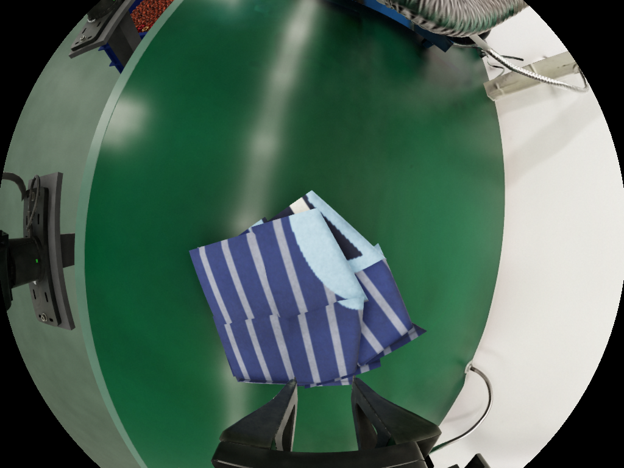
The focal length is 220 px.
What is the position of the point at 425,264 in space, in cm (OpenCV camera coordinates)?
(17.5, 4.7, 30.2)

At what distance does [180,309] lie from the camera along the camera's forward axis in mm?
207

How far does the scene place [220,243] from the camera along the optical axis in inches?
6.95

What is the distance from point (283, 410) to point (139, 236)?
22.8 centimetres

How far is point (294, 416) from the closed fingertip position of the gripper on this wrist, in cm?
3.0

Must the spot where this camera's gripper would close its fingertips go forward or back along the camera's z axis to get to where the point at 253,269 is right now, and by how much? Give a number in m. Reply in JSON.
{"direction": "forward", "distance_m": 0.058}

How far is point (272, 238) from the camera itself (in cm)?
17.0

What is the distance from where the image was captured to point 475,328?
0.371m

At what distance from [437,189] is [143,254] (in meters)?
0.417

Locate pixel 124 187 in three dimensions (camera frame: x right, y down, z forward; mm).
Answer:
(-217, -53, 181)

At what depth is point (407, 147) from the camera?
0.931ft

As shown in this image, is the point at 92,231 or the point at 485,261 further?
the point at 485,261

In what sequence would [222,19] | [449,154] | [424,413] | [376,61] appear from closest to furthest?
[222,19]
[376,61]
[449,154]
[424,413]

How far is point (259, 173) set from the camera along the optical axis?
0.746 ft

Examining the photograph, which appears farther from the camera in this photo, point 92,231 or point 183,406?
point 183,406

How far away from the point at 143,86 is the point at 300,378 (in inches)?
15.24

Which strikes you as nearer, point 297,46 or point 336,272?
point 336,272

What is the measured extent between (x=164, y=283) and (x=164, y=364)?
11.6cm

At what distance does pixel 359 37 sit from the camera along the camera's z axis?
10.07 inches

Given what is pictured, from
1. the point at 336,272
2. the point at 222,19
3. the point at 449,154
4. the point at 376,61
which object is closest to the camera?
the point at 336,272

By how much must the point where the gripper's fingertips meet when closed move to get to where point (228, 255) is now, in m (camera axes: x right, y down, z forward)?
(-0.079, -0.080, 0.059)

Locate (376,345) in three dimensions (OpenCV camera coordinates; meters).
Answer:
(0.055, 0.095, 0.163)

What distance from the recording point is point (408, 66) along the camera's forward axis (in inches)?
11.23

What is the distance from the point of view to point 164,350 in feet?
0.656

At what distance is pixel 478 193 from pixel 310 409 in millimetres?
495

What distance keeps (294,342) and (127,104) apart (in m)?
0.341

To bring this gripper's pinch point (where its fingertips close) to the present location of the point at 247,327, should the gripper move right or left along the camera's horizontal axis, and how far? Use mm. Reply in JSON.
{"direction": "left", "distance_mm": 69}
